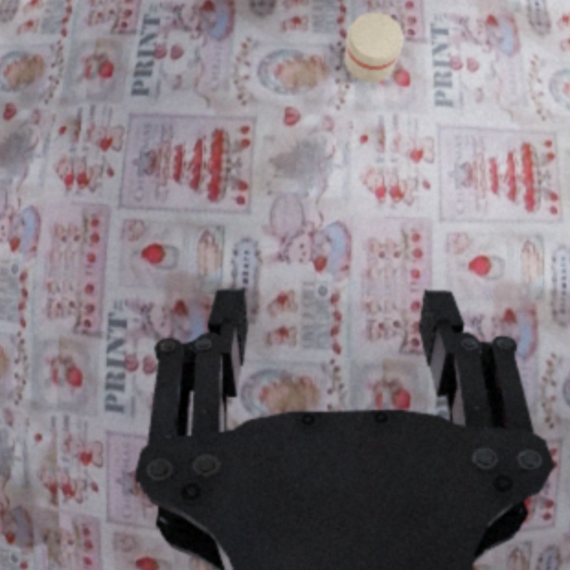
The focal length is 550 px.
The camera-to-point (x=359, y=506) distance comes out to 10.6 centimetres.
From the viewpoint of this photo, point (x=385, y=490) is 10.9 centimetres away.
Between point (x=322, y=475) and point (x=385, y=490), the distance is 1.3 centimetres.
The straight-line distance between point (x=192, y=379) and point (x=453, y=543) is 8.3 centimetres.
